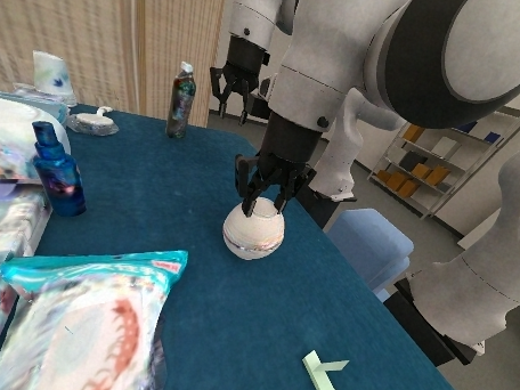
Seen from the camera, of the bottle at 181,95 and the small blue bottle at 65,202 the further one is the bottle.
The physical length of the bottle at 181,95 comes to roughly 0.210 m.
